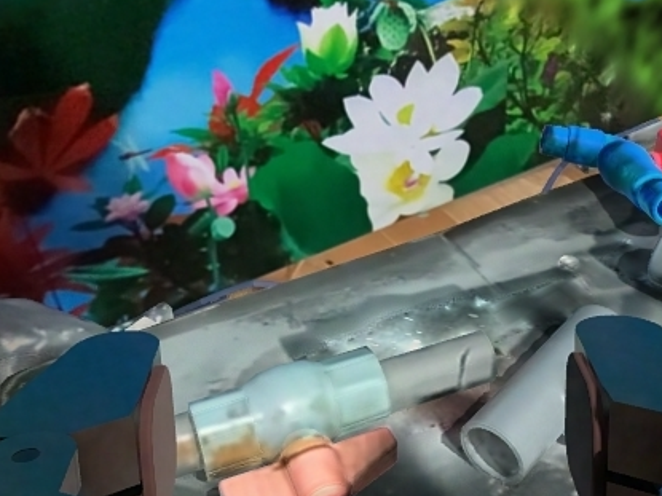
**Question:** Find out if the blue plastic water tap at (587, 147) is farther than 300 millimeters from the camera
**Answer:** Yes

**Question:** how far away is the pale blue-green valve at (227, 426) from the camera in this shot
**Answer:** 325 millimeters

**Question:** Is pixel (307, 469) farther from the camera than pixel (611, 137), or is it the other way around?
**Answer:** Pixel (611, 137)

